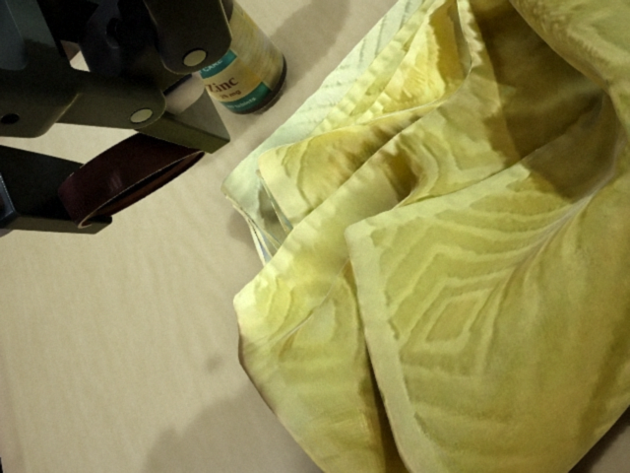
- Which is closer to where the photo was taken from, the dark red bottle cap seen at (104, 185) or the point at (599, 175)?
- the dark red bottle cap seen at (104, 185)
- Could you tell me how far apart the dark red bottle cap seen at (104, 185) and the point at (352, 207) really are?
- 12.1 cm
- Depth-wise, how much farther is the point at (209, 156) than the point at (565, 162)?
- 14.9 cm
